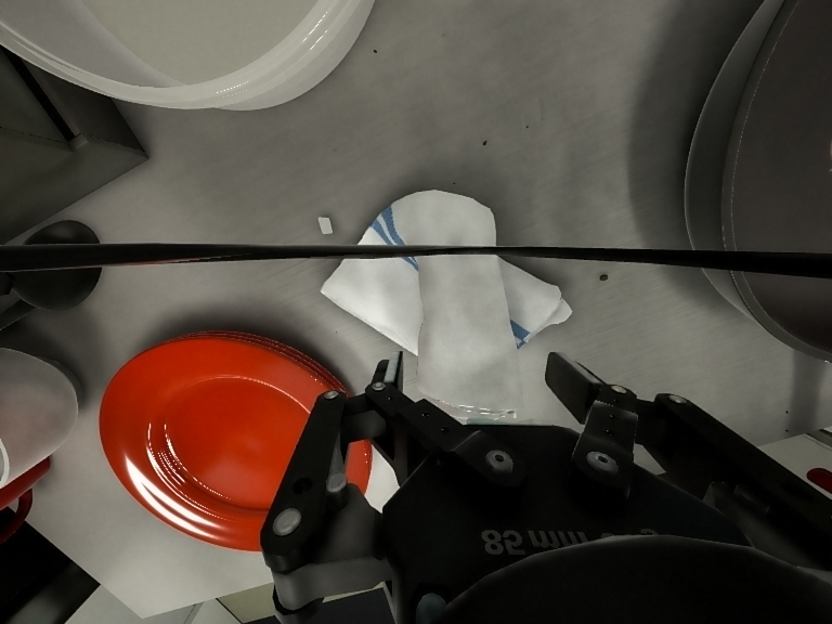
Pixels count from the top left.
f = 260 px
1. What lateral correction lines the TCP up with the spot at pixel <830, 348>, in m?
Around 0.270 m to the right.
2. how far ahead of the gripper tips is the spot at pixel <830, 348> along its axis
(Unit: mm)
Estimated 25 mm.
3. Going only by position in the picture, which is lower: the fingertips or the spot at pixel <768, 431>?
The spot at pixel <768, 431> is lower in the picture.
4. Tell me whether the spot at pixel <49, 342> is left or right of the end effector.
Easy: left.
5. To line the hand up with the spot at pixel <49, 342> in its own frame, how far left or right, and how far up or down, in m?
It's 0.399 m to the left and 0.026 m down.
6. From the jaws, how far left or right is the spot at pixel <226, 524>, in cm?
About 24.4 cm to the left, I think.
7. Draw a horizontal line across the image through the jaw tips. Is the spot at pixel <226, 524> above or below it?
The spot at pixel <226, 524> appears below the jaw tips in the image.
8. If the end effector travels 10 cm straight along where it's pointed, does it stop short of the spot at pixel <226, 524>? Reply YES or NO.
NO
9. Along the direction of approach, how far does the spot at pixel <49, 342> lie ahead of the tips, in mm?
Approximately 78 mm.
